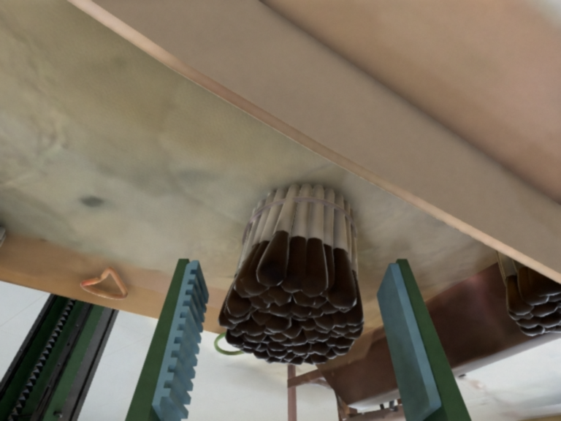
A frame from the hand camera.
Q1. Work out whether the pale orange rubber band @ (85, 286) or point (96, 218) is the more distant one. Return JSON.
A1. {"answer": "pale orange rubber band @ (85, 286)"}

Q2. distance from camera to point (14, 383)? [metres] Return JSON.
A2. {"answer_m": 0.660}

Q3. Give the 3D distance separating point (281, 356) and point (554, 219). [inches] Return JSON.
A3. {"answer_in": 3.9}

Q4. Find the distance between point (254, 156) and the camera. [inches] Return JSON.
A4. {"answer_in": 5.0}

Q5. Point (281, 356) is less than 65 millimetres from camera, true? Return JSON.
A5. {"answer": false}

